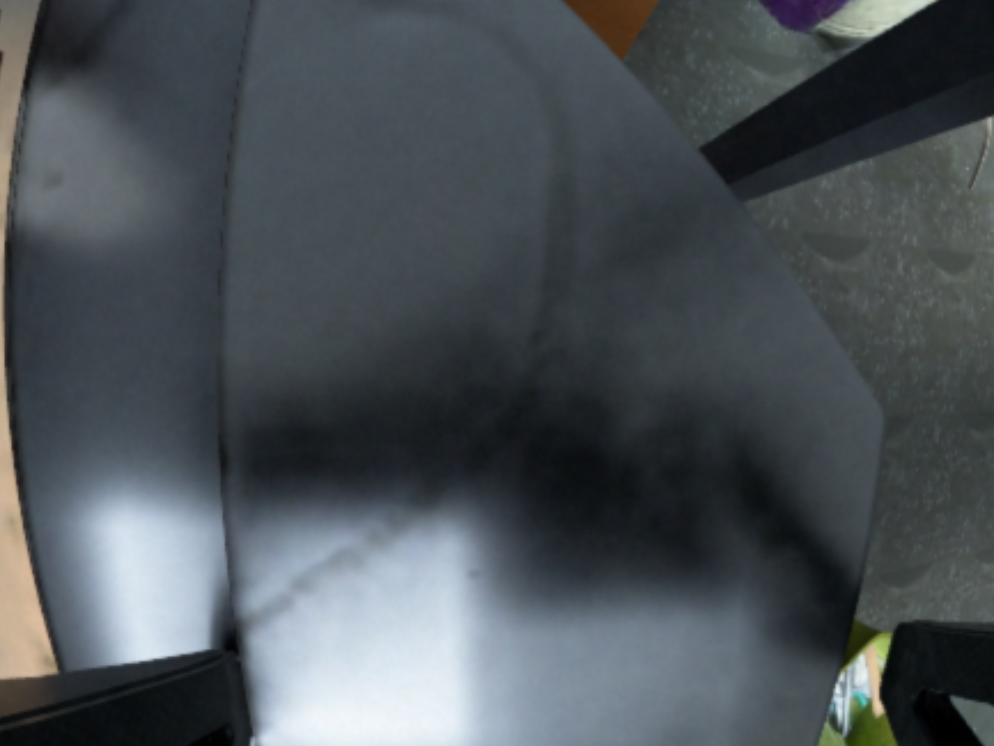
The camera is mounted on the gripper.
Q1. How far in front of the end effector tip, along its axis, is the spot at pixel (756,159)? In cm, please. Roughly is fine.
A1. 30cm

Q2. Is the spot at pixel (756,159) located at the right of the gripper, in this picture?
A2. Yep

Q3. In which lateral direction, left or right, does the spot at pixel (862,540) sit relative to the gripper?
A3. Right

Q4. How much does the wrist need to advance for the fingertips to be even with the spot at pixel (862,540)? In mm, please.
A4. 8mm

